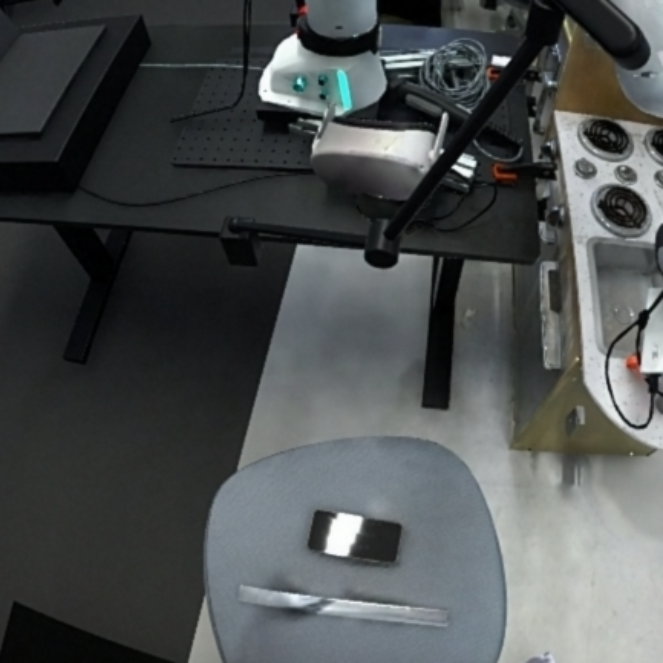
Distance between the metal strip at pixel (245, 594) and the coiled grey cable at pixel (460, 49) please
I need it in millimeters. Reply in plain English.
Answer: 1032 mm or so.
Range to the spot at (111, 155) in millimeters? Reply in plain English.
Answer: That's 1010 mm.
So how far away from us is the coiled grey cable at pixel (460, 49) in this picture in millimeters? Reply in plain English.
Answer: Around 989 mm.
Can you tell me which is farther away, the metal strip at pixel (245, 594) or the spot at (551, 604)? Reply in plain English.
Answer: That's the spot at (551, 604).
Depth to the headset at pixel (339, 149), please. I need it in millimeters. Reply in plain English.
Answer: 780 mm or so.
distance camera the phone at pixel (325, 527)
I need it in millimeters. Reply in plain English.
Answer: 915 mm.
